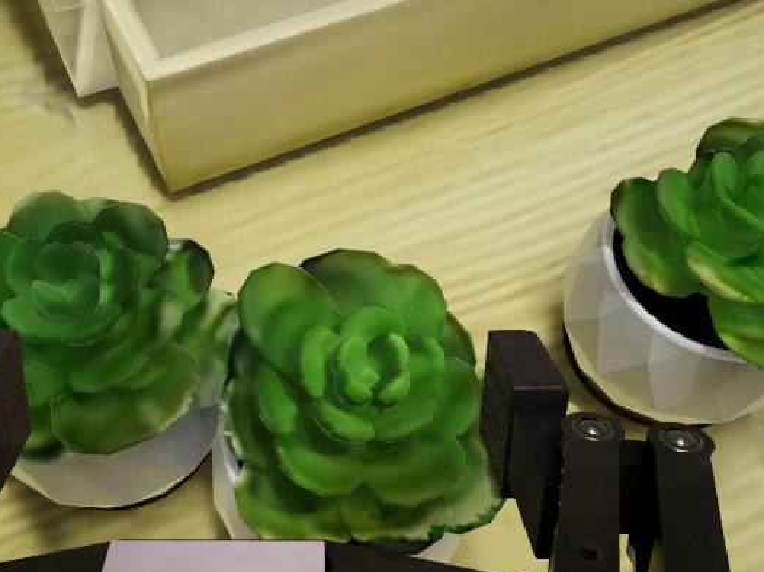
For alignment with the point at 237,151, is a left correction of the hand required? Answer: Yes
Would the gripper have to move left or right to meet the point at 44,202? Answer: Left
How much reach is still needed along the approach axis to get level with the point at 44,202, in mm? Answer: Approximately 77 mm
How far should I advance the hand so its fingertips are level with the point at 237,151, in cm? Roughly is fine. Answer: Approximately 16 cm
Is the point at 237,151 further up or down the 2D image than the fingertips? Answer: Up
